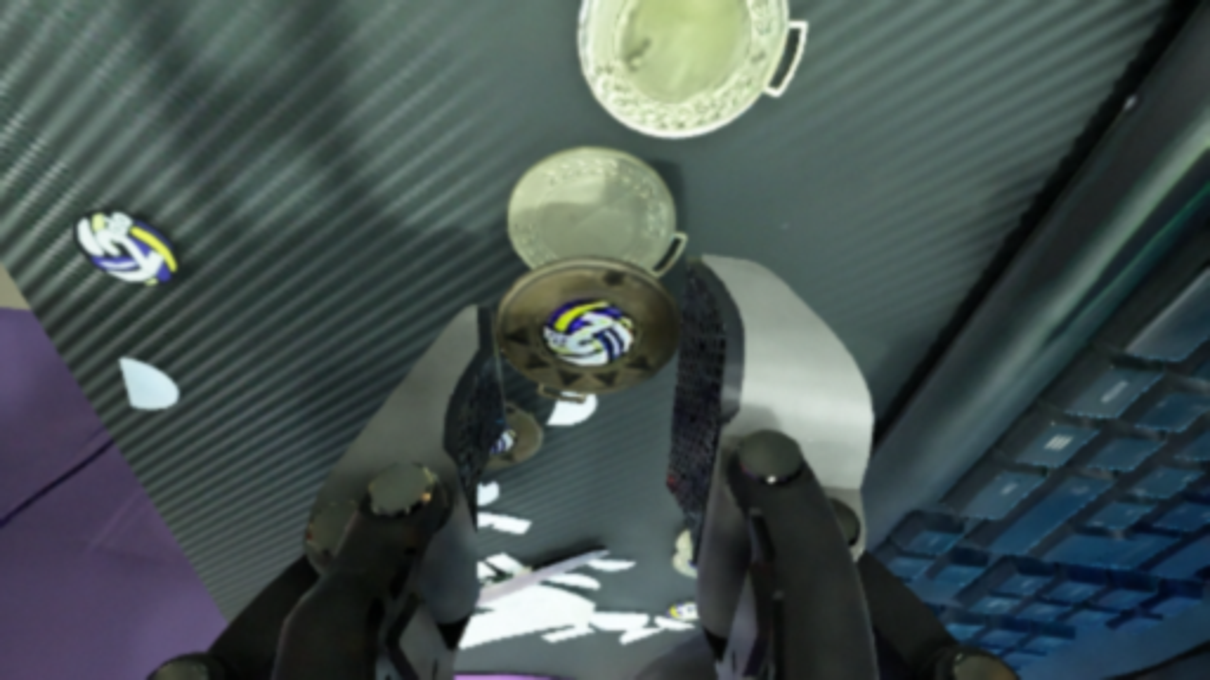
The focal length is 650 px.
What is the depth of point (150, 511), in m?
1.02
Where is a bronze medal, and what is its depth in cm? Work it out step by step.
Position in the image: (608, 317)
Endpoints: (503, 352), (675, 297)
Size in pixels = sqrt((675 - 503)^2 + (352 - 297)^2) = 181 px
Physical size: about 3.8 cm
Distance from the camera = focal length * physical size / size in pixels = 650 * 3.8 / 181 = 13.6 cm
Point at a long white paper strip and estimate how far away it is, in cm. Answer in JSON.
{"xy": [495, 619], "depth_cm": 29.9}
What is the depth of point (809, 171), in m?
0.14
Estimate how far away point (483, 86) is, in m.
0.12
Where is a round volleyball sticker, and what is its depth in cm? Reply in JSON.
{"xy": [98, 232], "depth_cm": 14.4}
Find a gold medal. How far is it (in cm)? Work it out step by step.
Position in the image: (641, 223)
Endpoints: (508, 203), (675, 215)
Size in pixels = sqrt((675 - 508)^2 + (215 - 203)^2) = 167 px
Physical size: about 3.6 cm
Distance from the camera = focal length * physical size / size in pixels = 650 * 3.6 / 167 = 14.0 cm
